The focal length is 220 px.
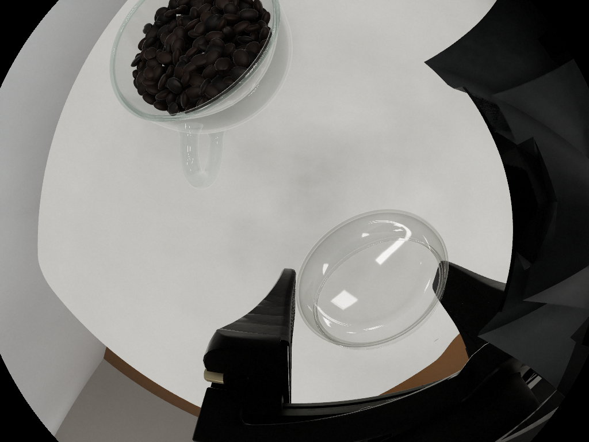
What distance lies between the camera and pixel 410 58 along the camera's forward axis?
0.127 metres

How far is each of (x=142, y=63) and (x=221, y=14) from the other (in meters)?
0.048

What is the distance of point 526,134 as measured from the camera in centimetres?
0.9

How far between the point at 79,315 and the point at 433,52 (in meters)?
0.596

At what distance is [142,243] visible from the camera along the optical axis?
182 millimetres

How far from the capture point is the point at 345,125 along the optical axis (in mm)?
149

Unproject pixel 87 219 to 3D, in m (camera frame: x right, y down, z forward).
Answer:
(-0.234, -0.002, 0.175)

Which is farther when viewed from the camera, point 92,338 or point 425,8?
point 92,338

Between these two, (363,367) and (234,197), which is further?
(363,367)

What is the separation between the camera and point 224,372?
5.0 centimetres

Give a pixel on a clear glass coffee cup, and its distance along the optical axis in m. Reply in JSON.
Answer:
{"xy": [248, 97], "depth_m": 0.088}

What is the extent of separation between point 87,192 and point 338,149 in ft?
0.841

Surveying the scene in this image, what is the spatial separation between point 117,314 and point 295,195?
0.293 m

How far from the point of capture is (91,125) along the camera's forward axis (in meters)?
0.142

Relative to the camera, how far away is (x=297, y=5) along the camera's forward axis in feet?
0.378

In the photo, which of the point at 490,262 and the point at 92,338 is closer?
the point at 490,262

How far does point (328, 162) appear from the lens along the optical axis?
15.8 centimetres

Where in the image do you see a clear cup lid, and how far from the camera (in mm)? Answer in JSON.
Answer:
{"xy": [367, 255], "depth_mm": 114}

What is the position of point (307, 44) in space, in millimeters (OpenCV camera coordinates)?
(10, -130, 128)
